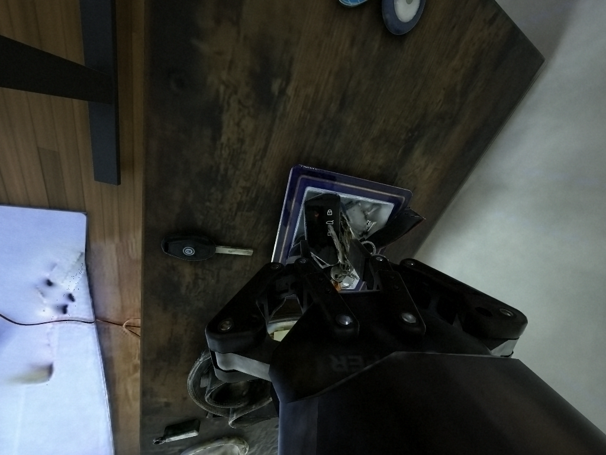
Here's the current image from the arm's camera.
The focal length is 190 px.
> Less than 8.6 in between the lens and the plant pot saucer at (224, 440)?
No
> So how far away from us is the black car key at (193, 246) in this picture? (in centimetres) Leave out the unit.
18.9
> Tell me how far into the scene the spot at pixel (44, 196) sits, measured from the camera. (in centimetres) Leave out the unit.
75.2
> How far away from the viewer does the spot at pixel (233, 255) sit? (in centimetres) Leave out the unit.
21.9
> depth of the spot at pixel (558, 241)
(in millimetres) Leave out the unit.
179
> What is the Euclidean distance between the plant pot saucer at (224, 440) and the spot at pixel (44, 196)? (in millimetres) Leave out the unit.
1109
